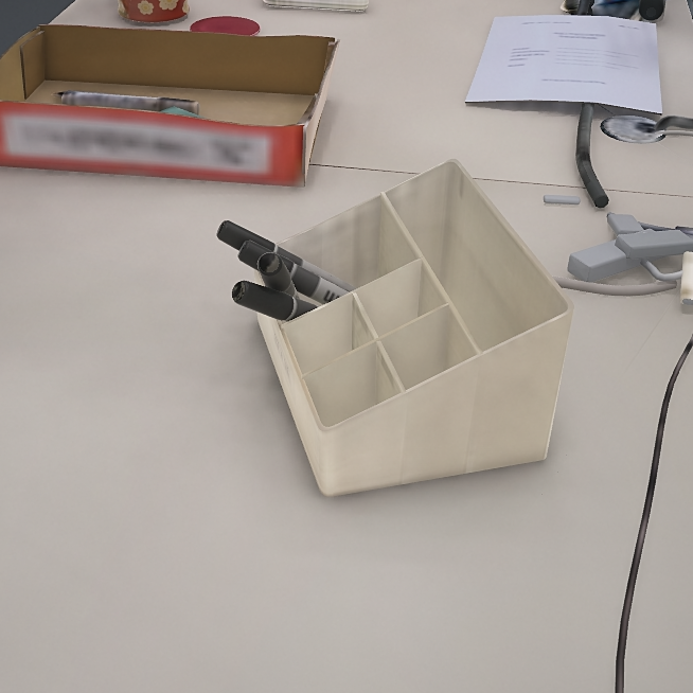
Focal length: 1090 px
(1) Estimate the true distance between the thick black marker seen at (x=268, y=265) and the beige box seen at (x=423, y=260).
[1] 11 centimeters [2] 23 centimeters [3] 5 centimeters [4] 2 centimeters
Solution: 1
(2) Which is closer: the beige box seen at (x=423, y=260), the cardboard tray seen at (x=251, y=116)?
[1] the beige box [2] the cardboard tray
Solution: 1
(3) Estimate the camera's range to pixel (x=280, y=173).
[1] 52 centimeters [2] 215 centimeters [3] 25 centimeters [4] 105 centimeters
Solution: 4
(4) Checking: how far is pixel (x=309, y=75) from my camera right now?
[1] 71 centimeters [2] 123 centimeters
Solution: 2
